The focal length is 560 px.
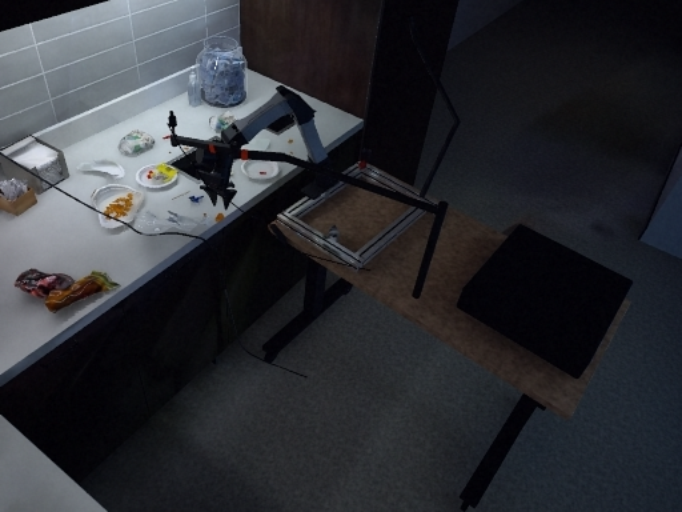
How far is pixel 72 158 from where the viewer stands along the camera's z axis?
213.2 centimetres

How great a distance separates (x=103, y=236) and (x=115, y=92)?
2.461ft

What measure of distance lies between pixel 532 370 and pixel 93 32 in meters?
1.945

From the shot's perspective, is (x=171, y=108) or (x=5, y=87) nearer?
(x=5, y=87)

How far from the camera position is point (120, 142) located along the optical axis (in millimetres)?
2193

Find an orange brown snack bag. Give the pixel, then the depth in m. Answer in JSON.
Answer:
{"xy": [104, 284], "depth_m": 1.684}

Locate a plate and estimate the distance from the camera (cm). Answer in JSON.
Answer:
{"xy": [111, 192], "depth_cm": 198.9}

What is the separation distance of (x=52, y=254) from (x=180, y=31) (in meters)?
1.181

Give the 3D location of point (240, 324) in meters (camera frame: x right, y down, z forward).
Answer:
(-0.457, 0.312, 2.526)

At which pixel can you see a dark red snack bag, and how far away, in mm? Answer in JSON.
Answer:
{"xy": [29, 282], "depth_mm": 1616}

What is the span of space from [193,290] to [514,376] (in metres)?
1.166

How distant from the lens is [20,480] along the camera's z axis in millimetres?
1260

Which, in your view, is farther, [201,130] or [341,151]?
[341,151]

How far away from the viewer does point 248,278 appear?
7.818 feet

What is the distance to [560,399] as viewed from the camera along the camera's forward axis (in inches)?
64.18

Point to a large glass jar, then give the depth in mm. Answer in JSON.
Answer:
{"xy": [217, 64], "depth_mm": 2379}

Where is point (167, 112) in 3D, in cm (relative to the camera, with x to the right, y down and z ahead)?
(-76.2, -62.8, 243.5)

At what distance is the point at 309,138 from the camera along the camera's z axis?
1961mm

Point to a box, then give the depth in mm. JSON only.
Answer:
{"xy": [19, 202], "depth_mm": 1853}

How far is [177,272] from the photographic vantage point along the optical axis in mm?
1930

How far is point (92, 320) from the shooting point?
1644mm

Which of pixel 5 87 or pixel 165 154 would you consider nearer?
pixel 5 87
